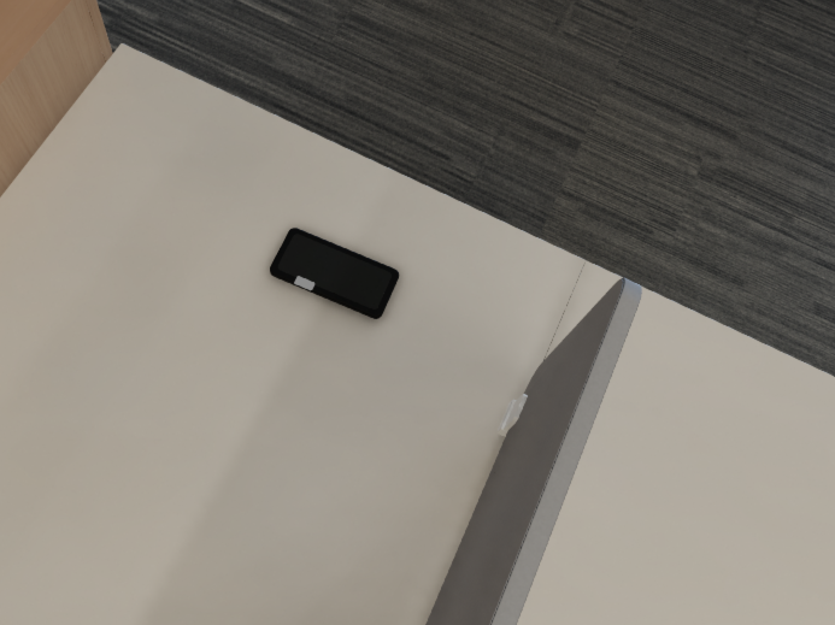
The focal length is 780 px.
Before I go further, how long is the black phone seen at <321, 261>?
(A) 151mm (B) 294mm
A
